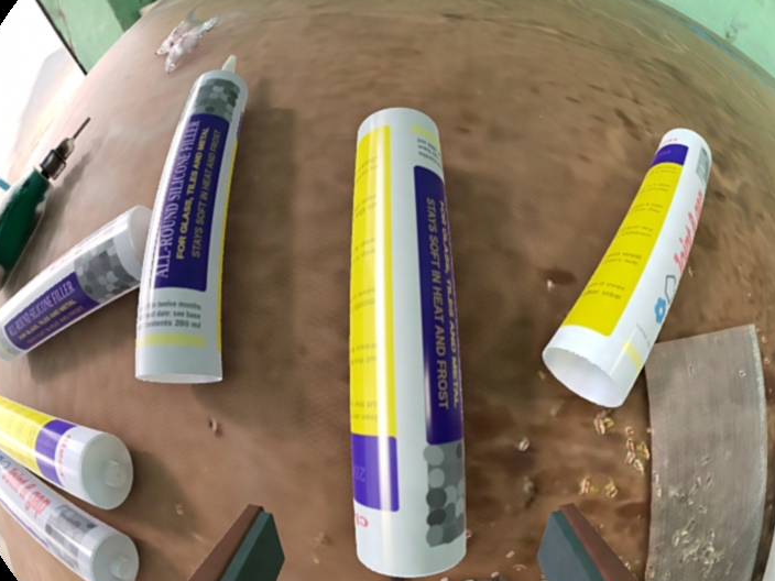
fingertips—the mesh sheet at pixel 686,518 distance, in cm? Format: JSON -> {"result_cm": 20.3}
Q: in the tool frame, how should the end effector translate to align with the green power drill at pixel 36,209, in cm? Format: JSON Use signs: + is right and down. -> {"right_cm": -39.2, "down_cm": -14.4}
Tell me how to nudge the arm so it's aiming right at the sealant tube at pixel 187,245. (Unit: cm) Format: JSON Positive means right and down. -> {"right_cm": -11.1, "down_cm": -8.4}
